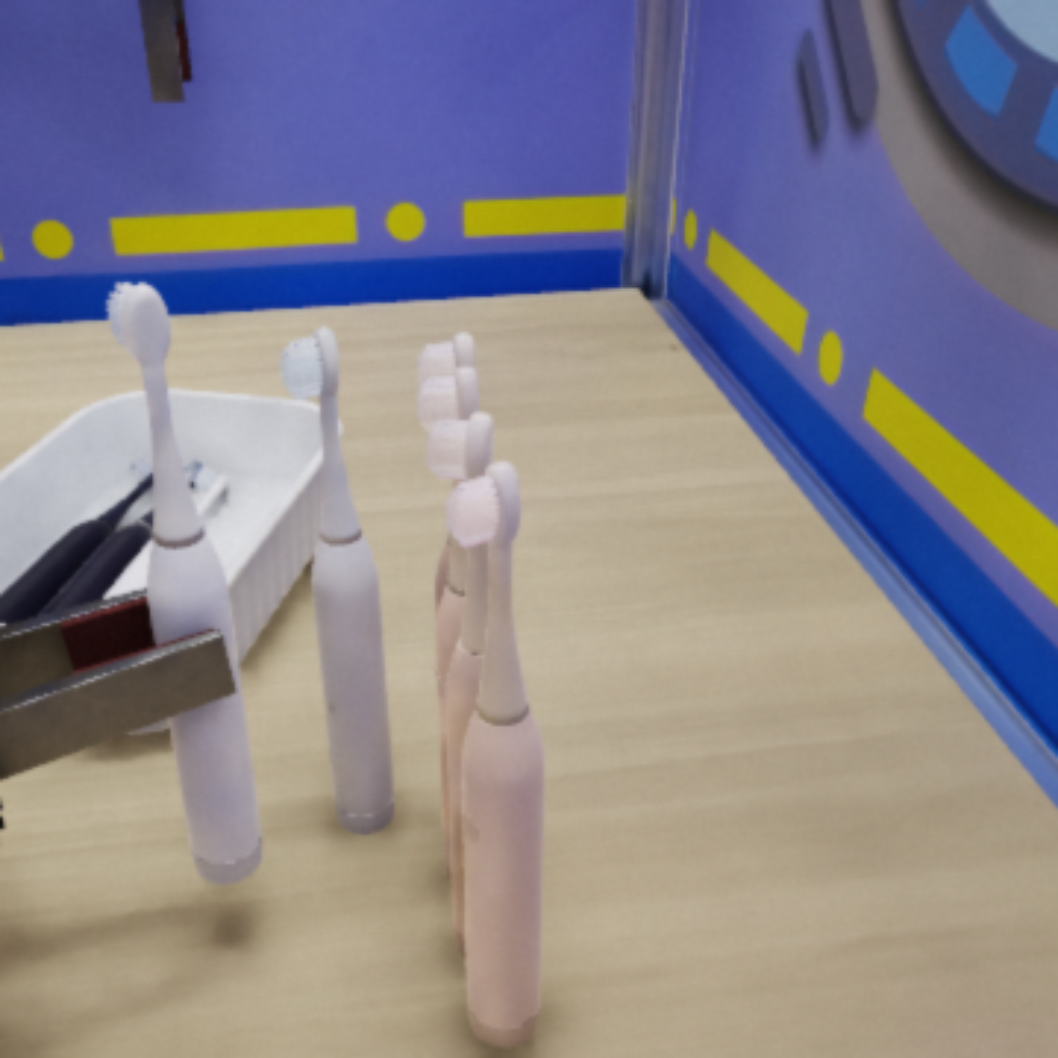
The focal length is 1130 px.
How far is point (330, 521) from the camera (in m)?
0.384
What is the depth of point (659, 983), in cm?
39.1
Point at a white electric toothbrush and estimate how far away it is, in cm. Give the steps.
Pixel: (210, 771)
Endpoints: (147, 587), (225, 576)
Size in pixels = sqrt((225 - 147)^2 + (587 - 576)^2) = 79 px
Real size: about 2.3 cm
Depth = focal length * real size / size in pixels = 1130 * 2.3 / 79 = 32.9 cm
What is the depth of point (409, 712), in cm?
51.8
